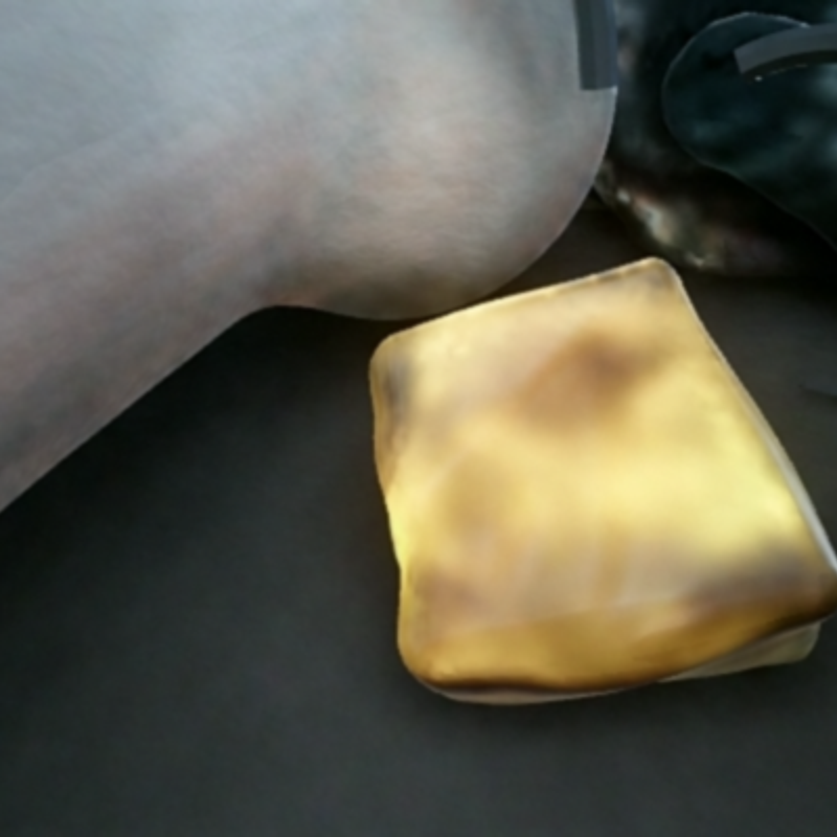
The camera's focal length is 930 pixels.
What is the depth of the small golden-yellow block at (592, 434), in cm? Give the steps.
Physical size ≈ 5.4 cm
Opposite edges: (567, 282), (635, 688)
Size in the image = √((635 - 567)² + (688 - 282)²) = 412 px
Distance from the camera = focal length · physical size / size in the image = 930 · 5.4 / 412 = 12.2 cm
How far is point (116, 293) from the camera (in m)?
0.113
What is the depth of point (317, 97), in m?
0.134
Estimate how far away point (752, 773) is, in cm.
11.8
